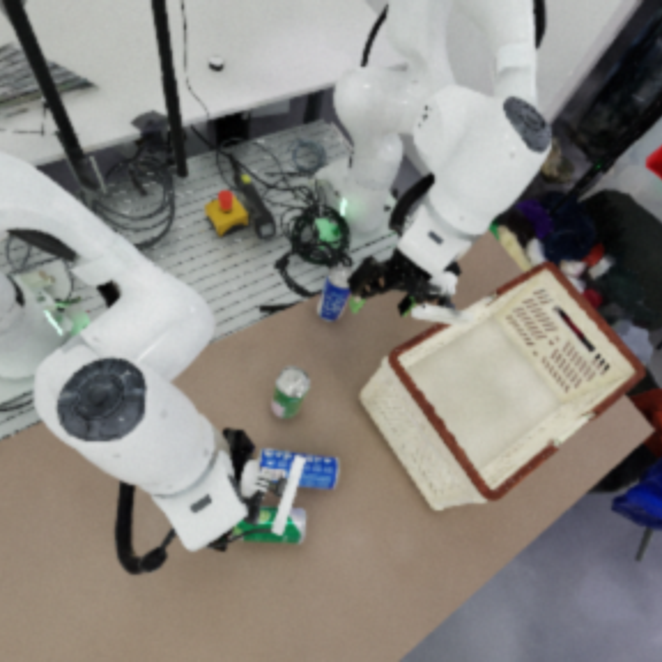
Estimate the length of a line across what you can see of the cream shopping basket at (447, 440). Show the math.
True size ≈ 43.0 cm
Opposite edges: (402, 461), (590, 304)
Apparent size = sqrt((590 - 402)^2 + (461 - 304)^2) = 245 px
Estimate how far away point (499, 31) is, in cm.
60.0
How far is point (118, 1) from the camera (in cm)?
121.6
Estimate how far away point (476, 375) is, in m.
0.930
